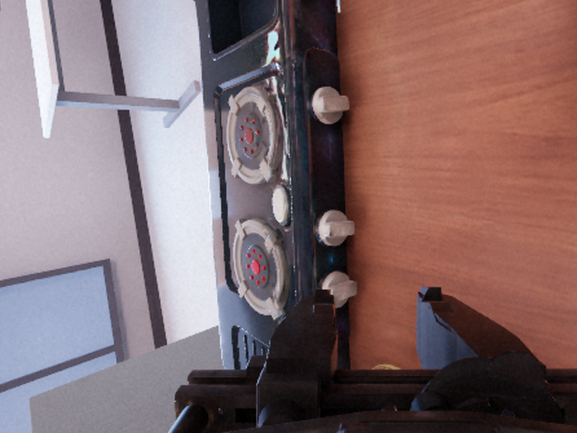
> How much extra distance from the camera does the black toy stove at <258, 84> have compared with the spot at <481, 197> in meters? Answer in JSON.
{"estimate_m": 0.094}
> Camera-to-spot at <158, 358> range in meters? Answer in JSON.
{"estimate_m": 0.536}
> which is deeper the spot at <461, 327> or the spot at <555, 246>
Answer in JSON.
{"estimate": "spot at <555, 246>"}
